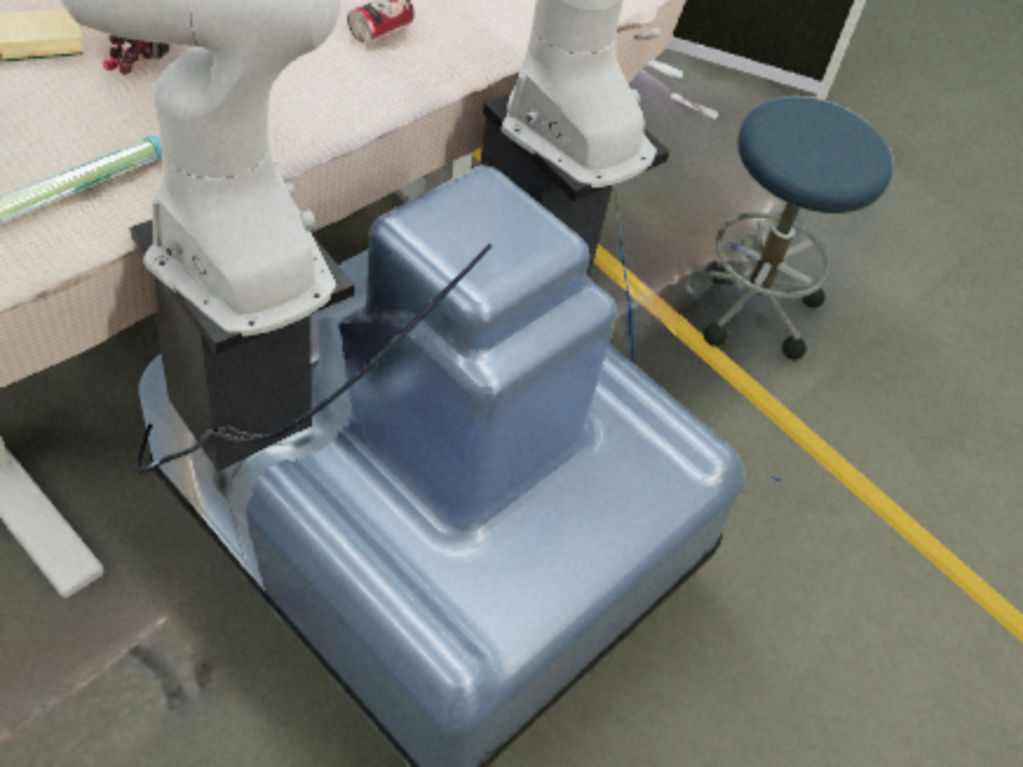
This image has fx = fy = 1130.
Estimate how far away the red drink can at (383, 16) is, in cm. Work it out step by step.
Physical size ≈ 9.7 cm
Edge pixels: (350, 30), (412, 5)
Apparent size = √((412 - 350)² + (30 - 5)²) = 67 px
Depth = focal length × physical size / apparent size = 1130 × 9.7 / 67 = 163.6 cm
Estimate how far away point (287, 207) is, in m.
1.24
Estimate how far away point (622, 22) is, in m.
1.78
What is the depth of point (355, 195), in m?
1.56
